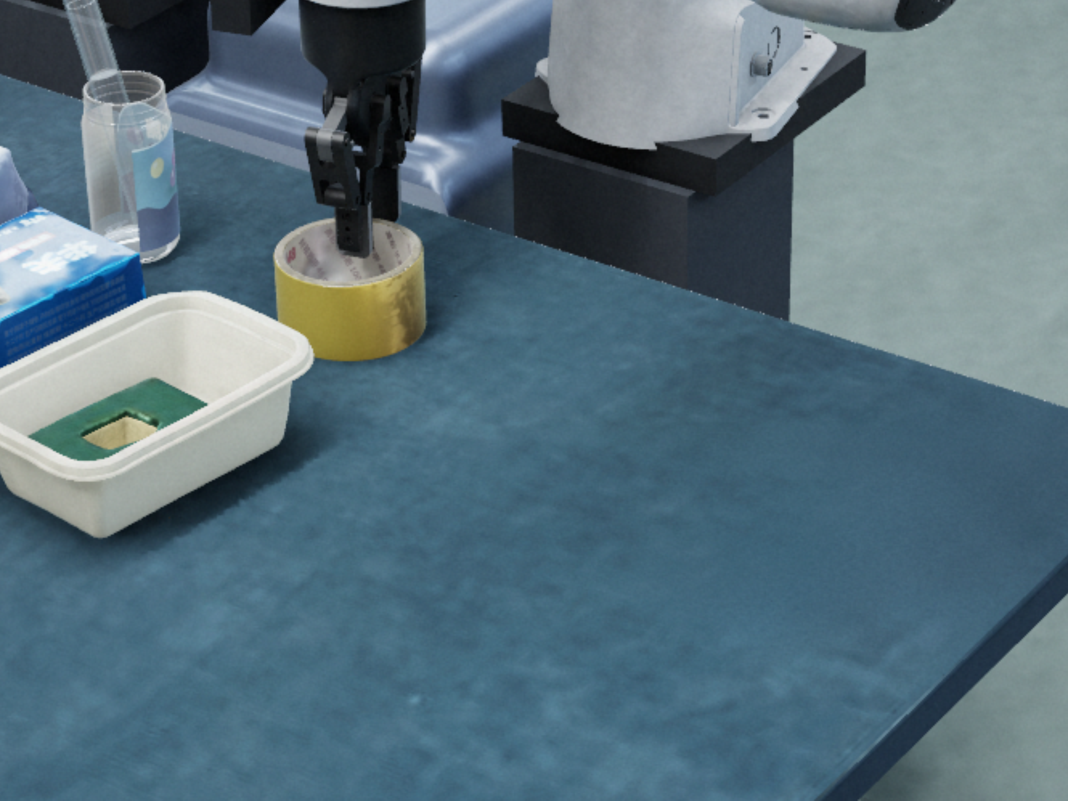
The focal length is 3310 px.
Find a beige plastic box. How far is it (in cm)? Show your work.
Position in the image: (233, 347)
Opposite edges: (3, 478), (296, 331)
Size in pixels = sqrt((296 - 3)^2 + (478 - 331)^2) = 328 px
Physical size ≈ 18.5 cm
Depth = focal length * physical size / size in pixels = 3310 * 18.5 / 328 = 186.7 cm
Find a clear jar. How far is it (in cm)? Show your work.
Position in the image: (137, 169)
Opposite edges: (85, 171), (174, 163)
Size in pixels = sqrt((174 - 85)^2 + (171 - 163)^2) = 89 px
Physical size ≈ 5.6 cm
Depth = focal length * physical size / size in pixels = 3310 * 5.6 / 89 = 208.3 cm
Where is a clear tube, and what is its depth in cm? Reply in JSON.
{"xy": [105, 87], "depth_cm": 205.3}
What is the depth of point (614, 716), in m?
1.674
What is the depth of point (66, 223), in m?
2.029
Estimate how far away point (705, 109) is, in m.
2.188
